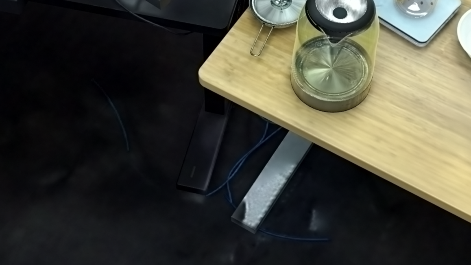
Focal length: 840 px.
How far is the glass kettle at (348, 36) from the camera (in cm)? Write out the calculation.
Physical span ≈ 14.5 cm
Edges: (296, 29), (377, 41)
Apparent span = √((377 − 296)² + (41 − 29)²) = 82 px
Distance from the camera = focal length × physical span ÷ apparent span = 840 × 14.5 ÷ 82 = 148.5 cm
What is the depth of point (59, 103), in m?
2.49
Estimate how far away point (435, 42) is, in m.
1.70
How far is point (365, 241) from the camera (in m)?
2.25
